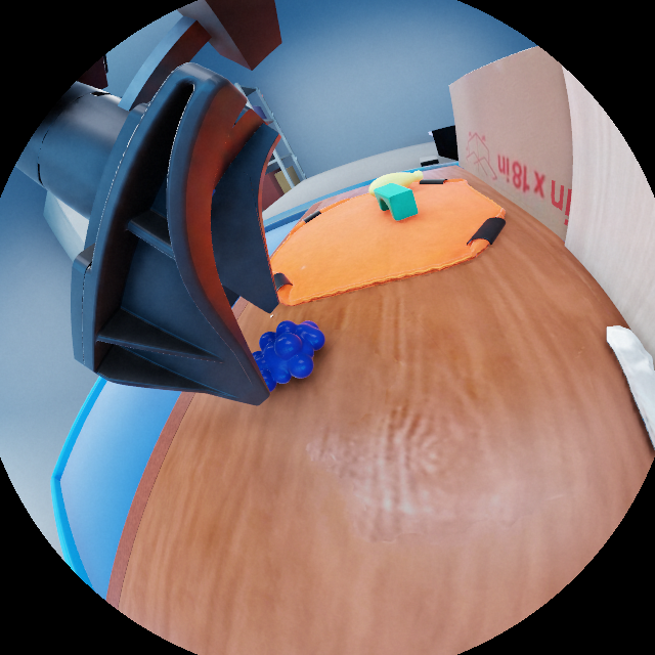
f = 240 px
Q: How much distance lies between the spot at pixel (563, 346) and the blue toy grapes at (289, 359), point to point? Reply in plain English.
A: roughly 16.1 centimeters
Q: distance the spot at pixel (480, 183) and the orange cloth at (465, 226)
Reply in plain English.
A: Somewhere around 16.6 centimeters.
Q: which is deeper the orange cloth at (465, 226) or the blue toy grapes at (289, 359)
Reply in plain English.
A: That would be the orange cloth.
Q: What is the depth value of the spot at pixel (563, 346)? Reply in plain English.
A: Around 8.6 centimeters.
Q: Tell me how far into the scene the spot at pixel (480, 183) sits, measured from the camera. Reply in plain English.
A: The camera is 26.7 centimeters from the spot at pixel (480, 183).
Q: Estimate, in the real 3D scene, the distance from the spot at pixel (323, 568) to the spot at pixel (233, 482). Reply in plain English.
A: I'd say 7.2 centimeters.
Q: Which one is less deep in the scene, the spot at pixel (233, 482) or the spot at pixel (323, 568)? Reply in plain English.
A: That would be the spot at pixel (323, 568).
